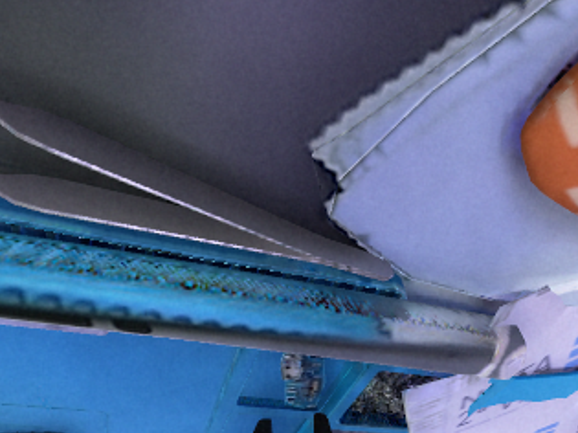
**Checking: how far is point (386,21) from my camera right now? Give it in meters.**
0.067m

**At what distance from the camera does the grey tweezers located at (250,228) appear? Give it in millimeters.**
83mm

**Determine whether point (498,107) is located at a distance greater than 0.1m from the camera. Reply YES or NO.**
NO

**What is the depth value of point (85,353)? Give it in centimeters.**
12.1cm

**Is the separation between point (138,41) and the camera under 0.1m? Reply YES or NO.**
YES

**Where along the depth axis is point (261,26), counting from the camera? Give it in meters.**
0.067m

